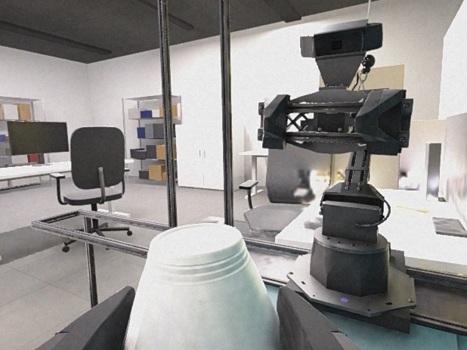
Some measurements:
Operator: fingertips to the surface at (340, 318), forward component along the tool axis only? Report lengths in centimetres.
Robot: 29.1 centimetres
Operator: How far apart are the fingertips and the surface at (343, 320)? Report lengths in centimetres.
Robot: 43.7 centimetres
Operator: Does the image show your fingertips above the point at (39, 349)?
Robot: yes
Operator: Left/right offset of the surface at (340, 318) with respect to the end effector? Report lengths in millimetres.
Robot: 189 millimetres to the right
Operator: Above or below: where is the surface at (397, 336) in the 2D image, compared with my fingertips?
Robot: below
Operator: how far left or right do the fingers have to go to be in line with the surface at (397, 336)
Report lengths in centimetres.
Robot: 25.6 centimetres to the right
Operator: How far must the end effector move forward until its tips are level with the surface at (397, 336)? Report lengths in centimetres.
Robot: 25.0 centimetres
